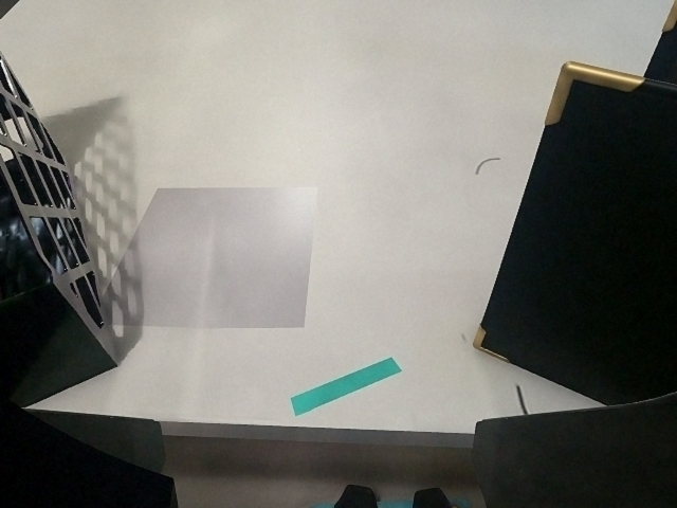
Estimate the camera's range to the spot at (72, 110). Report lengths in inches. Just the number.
22
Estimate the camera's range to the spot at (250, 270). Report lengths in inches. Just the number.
16
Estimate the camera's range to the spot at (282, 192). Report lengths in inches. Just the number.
18
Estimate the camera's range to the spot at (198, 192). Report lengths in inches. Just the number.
18
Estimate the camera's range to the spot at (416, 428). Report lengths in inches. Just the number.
12
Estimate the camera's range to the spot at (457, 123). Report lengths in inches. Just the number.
20
